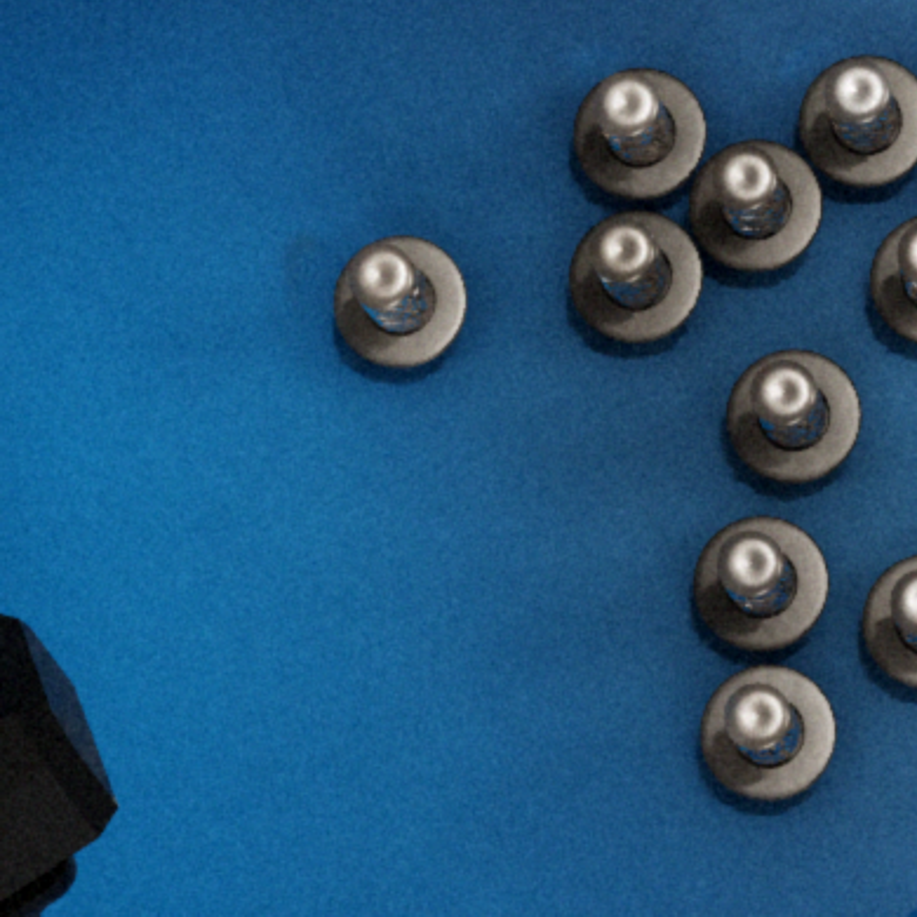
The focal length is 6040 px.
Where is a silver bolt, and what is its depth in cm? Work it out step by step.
Position in the image: (859, 130)
Endpoints: (830, 117), (893, 96)
Size in the image = √((893 − 830)² + (117 − 96)²) = 66 px
Physical size ≈ 1.6 cm
Distance = focal length × physical size ÷ size in the image = 6040 × 1.6 ÷ 66 = 146.4 cm
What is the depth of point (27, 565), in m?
1.491
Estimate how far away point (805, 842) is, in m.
1.465
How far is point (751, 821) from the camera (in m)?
1.467
